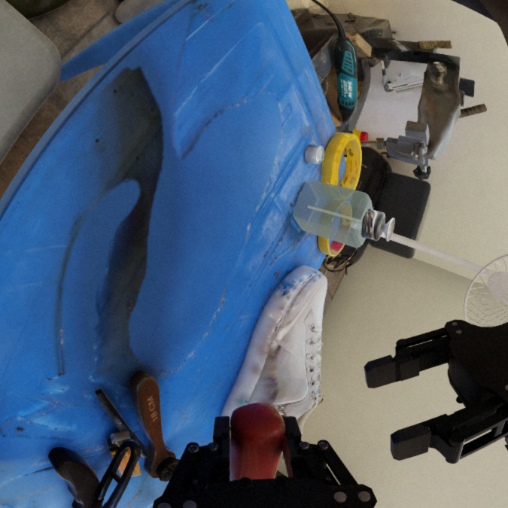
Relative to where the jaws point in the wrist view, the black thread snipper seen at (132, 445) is 7.5 cm down.
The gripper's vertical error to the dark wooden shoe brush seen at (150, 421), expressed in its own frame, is 7.2 cm down.
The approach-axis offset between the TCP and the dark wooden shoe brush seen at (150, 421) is 9.2 cm.
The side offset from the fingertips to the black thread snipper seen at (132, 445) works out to 10.3 cm left.
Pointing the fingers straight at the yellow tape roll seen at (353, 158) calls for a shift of 17.7 cm right and 21.3 cm up.
